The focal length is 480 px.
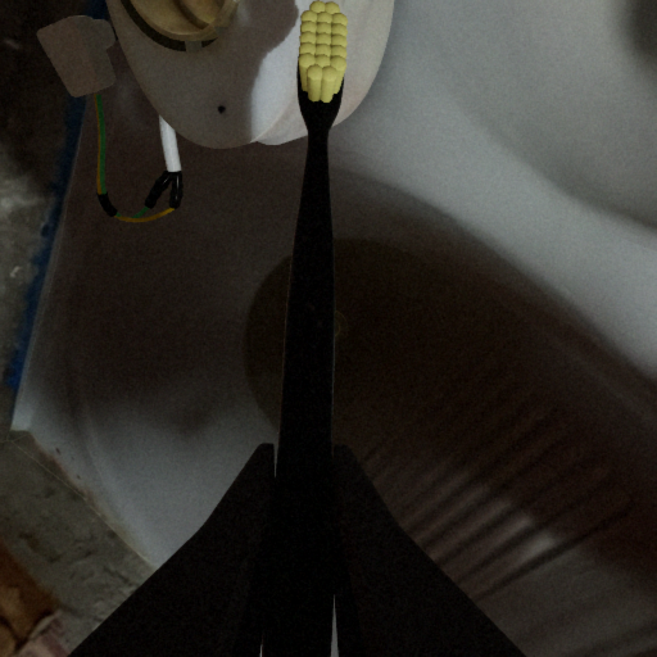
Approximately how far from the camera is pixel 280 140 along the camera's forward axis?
0.767 ft

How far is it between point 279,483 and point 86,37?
28.1 cm

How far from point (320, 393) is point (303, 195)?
0.051 metres

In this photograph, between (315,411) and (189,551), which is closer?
(189,551)

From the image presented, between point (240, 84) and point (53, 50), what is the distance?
0.164 metres

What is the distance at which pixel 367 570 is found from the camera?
0.063m

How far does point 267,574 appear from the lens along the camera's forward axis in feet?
0.318

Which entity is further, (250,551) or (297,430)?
(297,430)

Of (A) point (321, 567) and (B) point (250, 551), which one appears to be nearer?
(B) point (250, 551)

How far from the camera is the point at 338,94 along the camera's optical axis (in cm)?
13.3

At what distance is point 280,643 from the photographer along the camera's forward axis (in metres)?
0.092

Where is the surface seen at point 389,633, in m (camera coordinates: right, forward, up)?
(0.007, 0.052, -0.033)

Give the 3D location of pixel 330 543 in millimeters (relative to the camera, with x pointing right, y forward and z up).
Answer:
(0, 100, -45)

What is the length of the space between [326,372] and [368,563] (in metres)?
0.050

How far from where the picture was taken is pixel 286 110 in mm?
196

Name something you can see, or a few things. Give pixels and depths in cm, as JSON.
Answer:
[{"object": "black toothbrush", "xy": [307, 321], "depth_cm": 11.0}]

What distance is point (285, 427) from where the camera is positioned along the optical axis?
0.105 meters

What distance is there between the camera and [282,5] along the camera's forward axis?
0.565ft
